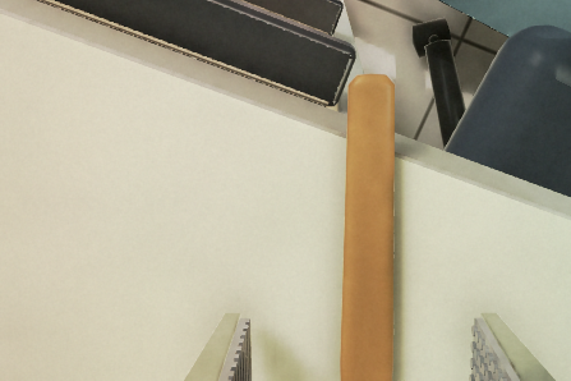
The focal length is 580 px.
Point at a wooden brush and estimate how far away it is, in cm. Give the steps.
Position in the image: (368, 284)
Opposite edges: (343, 227), (393, 227)
Size in pixels = 393 - 343 = 50 px
Real size: about 1.4 cm
Distance = focal length * real size / size in pixels = 580 * 1.4 / 50 = 16.2 cm
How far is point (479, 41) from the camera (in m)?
0.886
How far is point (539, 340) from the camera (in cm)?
18.7
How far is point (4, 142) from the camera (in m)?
0.163
